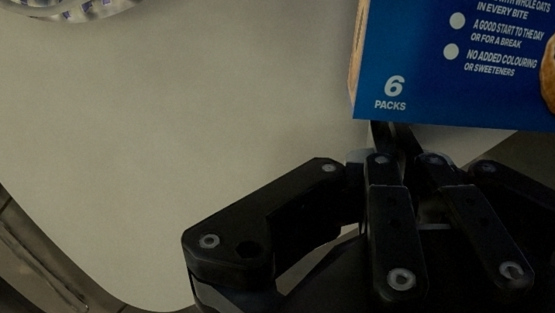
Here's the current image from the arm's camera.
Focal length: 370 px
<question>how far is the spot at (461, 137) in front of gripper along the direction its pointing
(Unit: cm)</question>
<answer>0.8 centimetres.</answer>
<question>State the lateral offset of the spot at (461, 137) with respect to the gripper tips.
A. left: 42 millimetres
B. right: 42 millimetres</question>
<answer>B</answer>
